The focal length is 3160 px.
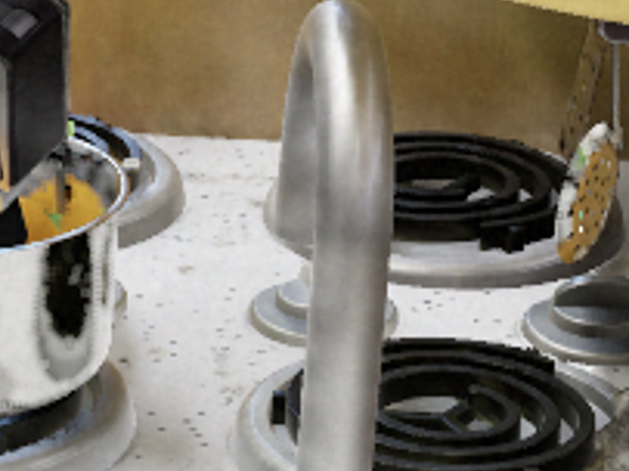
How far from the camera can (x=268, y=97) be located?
1269 millimetres

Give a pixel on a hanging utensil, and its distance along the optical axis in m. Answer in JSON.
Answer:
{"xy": [615, 144], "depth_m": 1.012}

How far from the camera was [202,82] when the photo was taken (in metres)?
1.27

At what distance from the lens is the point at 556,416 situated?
1000 millimetres

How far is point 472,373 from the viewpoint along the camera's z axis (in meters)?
1.03

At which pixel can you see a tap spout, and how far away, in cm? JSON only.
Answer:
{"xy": [354, 113], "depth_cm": 77.0}

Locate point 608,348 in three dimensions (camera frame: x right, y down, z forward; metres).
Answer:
(0.100, 0.038, 1.084)

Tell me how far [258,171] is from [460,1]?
0.341 ft

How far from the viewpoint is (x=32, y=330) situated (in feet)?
3.15

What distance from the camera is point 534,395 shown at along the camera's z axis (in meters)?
1.01

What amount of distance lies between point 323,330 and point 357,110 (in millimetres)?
55

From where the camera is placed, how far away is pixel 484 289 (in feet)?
3.74

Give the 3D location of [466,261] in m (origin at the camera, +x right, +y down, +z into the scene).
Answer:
(0.054, 0.009, 1.142)

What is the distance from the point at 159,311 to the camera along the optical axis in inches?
43.67
